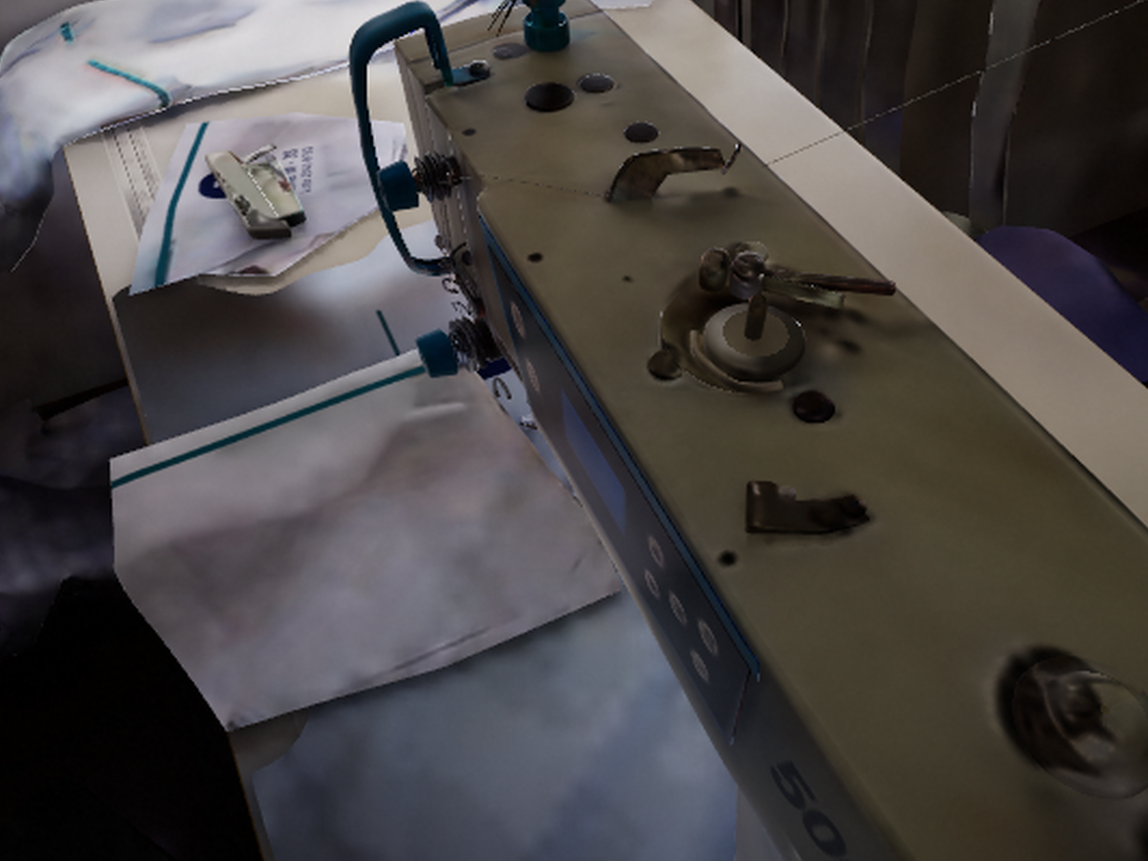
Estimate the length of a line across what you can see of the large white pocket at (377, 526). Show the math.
Actual span ≈ 21.4 cm
Edge pixels: (140, 612), (548, 465)
Span in the image = sqrt((548 - 140)^2 + (612 - 465)^2) = 434 px
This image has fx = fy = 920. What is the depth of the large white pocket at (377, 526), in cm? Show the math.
Distance = focal length * actual span / span in the image = 920 * 21.4 / 434 = 45.4 cm
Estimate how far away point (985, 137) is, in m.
1.161
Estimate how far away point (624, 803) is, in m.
0.397
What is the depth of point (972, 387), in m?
0.248
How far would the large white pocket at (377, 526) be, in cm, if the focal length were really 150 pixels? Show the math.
Distance = focal length * actual span / span in the image = 150 * 21.4 / 434 = 7.4 cm
